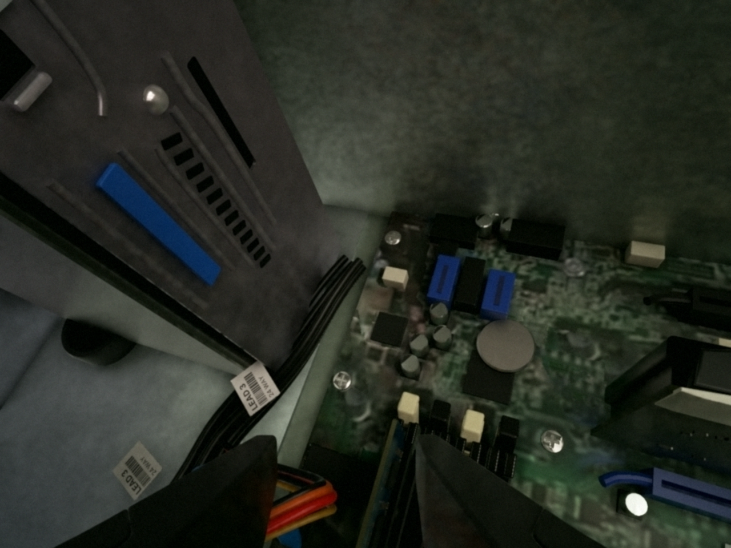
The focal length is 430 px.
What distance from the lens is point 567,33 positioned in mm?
103

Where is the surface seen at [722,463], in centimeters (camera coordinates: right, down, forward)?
(9.0, 4.8, 10.7)

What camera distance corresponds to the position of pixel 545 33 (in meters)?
0.105

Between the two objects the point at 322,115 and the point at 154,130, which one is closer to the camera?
the point at 154,130

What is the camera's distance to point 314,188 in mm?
156

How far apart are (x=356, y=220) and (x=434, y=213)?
0.037m

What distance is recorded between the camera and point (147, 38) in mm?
80

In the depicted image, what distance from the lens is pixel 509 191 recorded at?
6.25 inches

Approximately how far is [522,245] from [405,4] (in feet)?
0.312

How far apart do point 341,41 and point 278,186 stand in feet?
0.152

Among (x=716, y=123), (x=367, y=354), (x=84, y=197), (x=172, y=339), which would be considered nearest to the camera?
(x=84, y=197)

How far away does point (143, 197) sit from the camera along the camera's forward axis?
8.4 cm

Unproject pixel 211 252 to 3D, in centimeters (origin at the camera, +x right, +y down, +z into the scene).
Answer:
(-3.9, -0.5, 10.9)

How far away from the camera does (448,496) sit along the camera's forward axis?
6.3cm

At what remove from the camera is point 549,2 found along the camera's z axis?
0.324 feet

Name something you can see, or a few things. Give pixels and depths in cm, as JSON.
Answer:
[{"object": "installed ram module", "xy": [397, 431], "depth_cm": 12.1}]

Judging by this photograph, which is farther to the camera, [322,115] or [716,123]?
[322,115]
